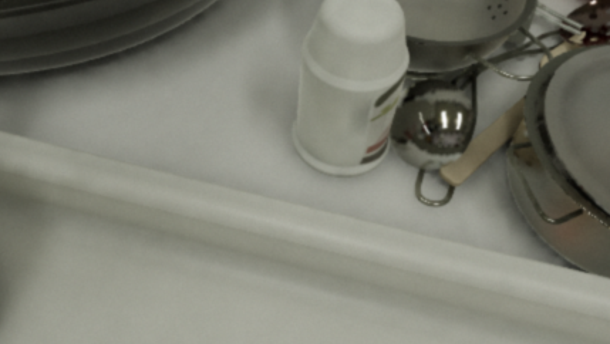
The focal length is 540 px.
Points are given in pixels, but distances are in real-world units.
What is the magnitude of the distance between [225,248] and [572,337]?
0.394 feet

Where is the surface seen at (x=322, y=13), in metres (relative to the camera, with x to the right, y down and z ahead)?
(0.006, -0.052, 0.178)

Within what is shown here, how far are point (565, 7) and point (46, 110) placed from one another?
0.271 meters

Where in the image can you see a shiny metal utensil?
(442,120)

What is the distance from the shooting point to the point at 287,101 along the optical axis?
9.68 inches

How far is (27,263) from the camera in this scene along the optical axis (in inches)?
7.46

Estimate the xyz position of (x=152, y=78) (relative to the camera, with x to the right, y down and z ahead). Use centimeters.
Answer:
(-7.0, -4.3, 24.9)

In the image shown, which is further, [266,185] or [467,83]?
[467,83]

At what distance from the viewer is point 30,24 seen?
19.6 cm

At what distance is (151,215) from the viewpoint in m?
0.184

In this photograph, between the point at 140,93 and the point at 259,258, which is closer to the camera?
the point at 259,258

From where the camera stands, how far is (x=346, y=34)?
0.565 feet

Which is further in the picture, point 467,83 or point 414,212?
point 467,83

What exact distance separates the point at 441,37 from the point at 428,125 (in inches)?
2.83

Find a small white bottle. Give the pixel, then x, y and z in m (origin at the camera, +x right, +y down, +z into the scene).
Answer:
(340,93), at (0.012, -0.027, 0.185)

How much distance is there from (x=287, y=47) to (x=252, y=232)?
4.74 inches

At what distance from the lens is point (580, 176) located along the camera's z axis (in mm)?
181

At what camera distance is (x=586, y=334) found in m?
0.175

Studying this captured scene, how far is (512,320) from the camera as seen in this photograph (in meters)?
0.179
